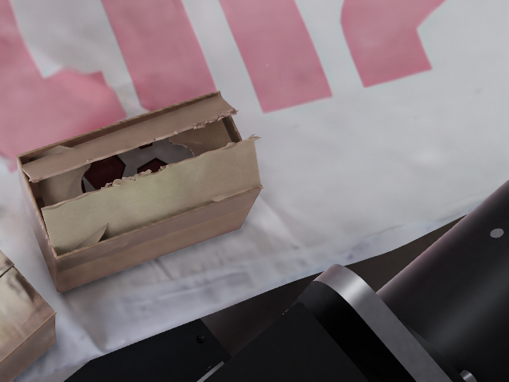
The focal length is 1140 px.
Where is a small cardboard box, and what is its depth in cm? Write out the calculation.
Position in the image: (52, 171)
Edge pixels: (31, 226), (255, 146)
Size in pixels = sqrt((255 - 31)**2 + (226 - 146)**2) = 238 px
Physical size ~ 22.8 cm
Distance from the camera = focal length * physical size / size in pixels = 1140 * 22.8 / 238 = 109.2 cm
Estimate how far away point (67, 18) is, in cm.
129.8
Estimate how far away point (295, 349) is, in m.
0.571
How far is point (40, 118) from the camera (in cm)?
125.4
